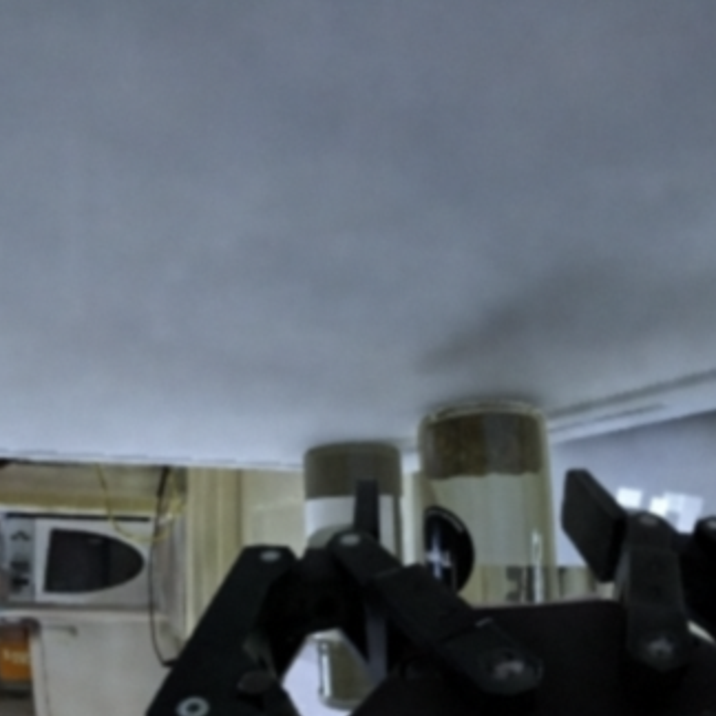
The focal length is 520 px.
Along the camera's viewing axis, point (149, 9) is 0.03 m out.
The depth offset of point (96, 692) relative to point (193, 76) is 1.17 m.
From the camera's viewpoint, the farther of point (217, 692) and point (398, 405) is point (398, 405).
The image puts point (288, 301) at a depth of 0.09 m.
